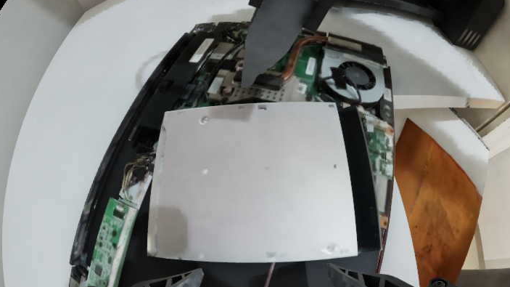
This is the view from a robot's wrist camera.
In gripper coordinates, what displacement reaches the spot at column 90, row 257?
left: 15.2 cm, down: 1.3 cm and forward: 2.4 cm

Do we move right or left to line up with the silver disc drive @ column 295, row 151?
right

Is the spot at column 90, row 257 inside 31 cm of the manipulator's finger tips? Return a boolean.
true

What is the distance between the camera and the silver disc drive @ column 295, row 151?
about 13.0 cm

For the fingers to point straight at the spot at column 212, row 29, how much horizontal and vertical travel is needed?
left: 5.9 cm and up: 22.1 cm

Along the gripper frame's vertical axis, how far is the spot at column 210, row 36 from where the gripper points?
up: 20.1 cm

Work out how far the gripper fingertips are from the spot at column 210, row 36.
about 22.4 cm

